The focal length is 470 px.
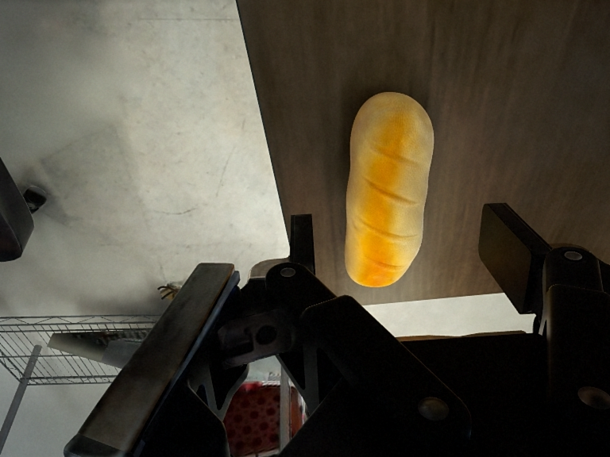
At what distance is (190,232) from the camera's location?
4.158 ft

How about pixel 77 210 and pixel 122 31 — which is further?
pixel 77 210

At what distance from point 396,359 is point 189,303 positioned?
0.05 metres

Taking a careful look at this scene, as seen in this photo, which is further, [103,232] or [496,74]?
[103,232]

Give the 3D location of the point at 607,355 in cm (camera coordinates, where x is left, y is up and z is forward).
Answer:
(-5.3, -2.2, 8.3)

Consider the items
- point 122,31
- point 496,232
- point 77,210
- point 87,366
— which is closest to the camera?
point 496,232

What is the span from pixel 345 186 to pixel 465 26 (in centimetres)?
7.7

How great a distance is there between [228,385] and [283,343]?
0.02 meters

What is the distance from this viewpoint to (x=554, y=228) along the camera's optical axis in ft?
0.73

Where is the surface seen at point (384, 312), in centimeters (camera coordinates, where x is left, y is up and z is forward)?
(-26.5, -27.8, 155.8)

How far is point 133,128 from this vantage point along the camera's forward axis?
1023 mm

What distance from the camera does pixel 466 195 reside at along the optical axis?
20.6cm

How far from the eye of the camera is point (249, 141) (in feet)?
3.45

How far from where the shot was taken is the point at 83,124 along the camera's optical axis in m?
1.01

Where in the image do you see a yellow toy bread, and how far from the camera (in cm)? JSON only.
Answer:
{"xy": [403, 149], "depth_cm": 15.7}

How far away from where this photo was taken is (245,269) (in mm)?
1385

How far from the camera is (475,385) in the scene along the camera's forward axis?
0.09m

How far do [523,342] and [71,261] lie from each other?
1.45 m
